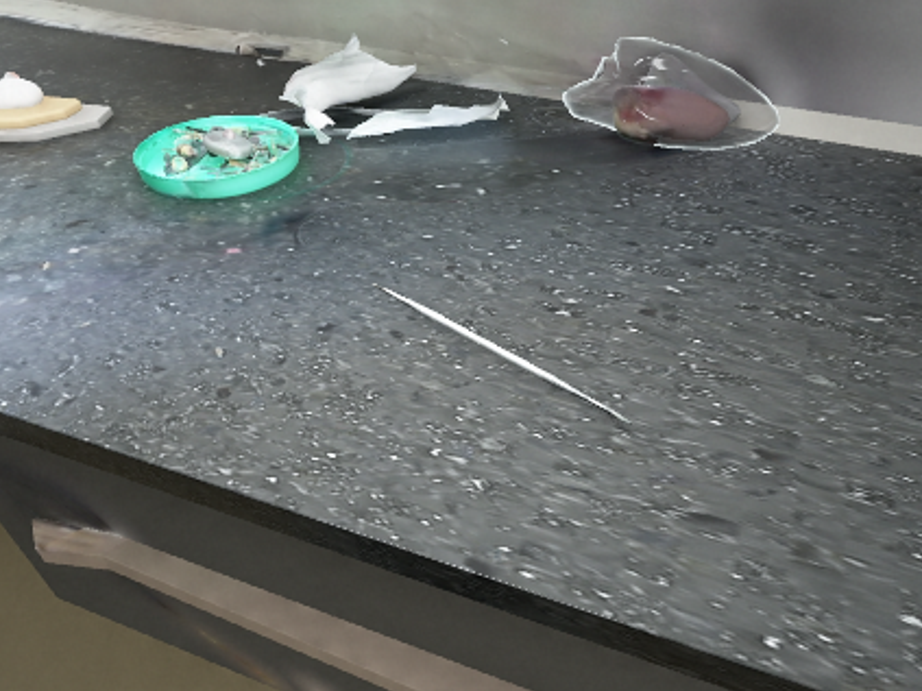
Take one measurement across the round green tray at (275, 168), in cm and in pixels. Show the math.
Physical size ≈ 11.7 cm
Edges: (133, 156), (298, 156)
Apparent size = 298 − 133 = 165 px
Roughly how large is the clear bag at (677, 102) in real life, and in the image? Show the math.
Physical size ≈ 14.4 cm
Edges: (597, 70), (764, 137)
Apparent size = √((764 − 597)² + (137 − 70)²) = 180 px
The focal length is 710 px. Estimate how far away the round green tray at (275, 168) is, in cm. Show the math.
Depth = focal length × physical size / apparent size = 710 × 11.7 / 165 = 50.3 cm
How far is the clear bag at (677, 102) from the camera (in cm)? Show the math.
Depth = focal length × physical size / apparent size = 710 × 14.4 / 180 = 56.8 cm
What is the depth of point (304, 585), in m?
0.360
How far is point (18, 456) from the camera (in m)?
0.388
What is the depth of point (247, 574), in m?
0.377
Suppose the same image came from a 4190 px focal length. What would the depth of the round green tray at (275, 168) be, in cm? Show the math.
Depth = focal length × physical size / apparent size = 4190 × 11.7 / 165 = 297.1 cm
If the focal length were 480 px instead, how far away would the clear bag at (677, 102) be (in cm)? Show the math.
Depth = focal length × physical size / apparent size = 480 × 14.4 / 180 = 38.4 cm
